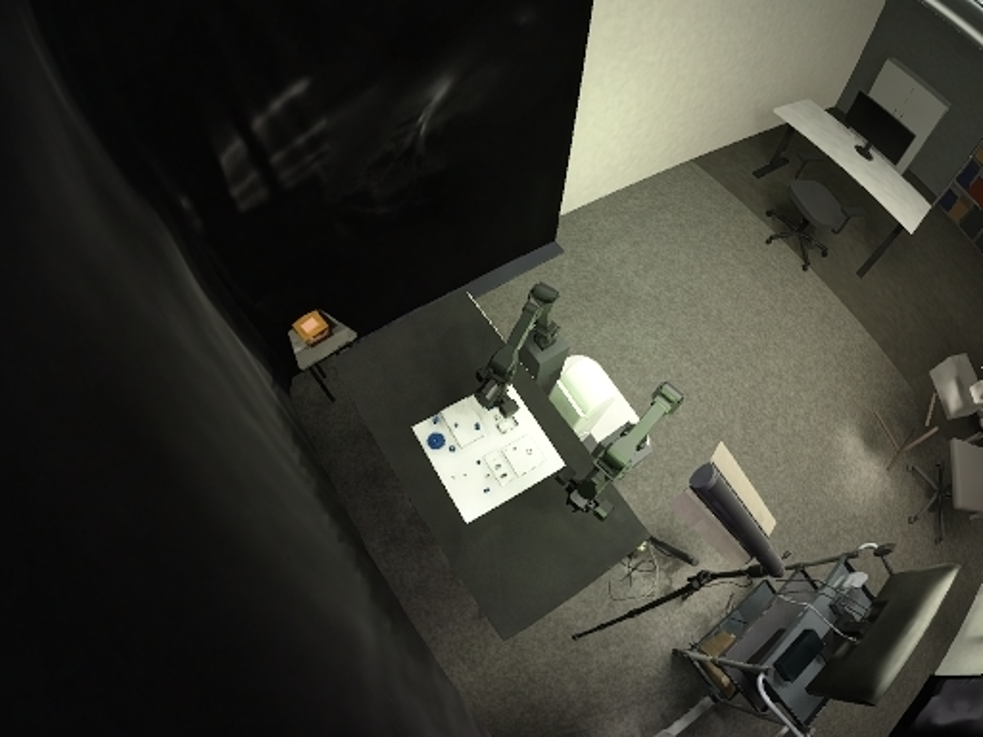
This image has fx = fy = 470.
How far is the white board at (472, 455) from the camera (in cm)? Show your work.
Physical size ≈ 38.1 cm
Edge pixels: (439, 475), (535, 420)
Apparent size = sqrt((535 - 439)^2 + (475 - 420)^2) = 111 px
Distance from the camera = focal length * physical size / apparent size = 470 * 38.1 / 111 = 161.3 cm
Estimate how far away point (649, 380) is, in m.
2.671
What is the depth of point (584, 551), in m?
1.431
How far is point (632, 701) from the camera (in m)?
1.868
